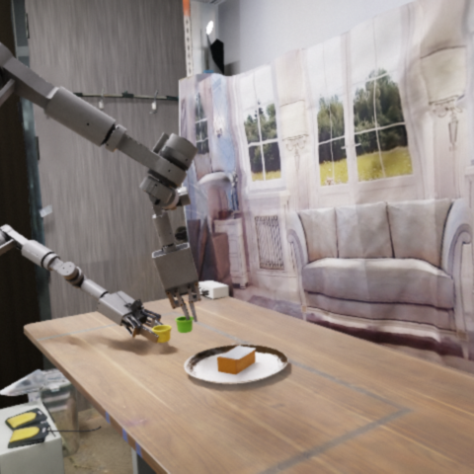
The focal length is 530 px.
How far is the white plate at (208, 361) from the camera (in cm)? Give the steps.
Physical size ≈ 26.0 cm
Opposite edges: (184, 363), (287, 363)
Size in pixels = 287 − 184 = 103 px
Distance = focal length × physical size / size in pixels = 530 × 26.0 / 103 = 133.8 cm
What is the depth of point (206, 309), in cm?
194.1
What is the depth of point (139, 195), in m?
3.226
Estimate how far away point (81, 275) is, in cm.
158.3
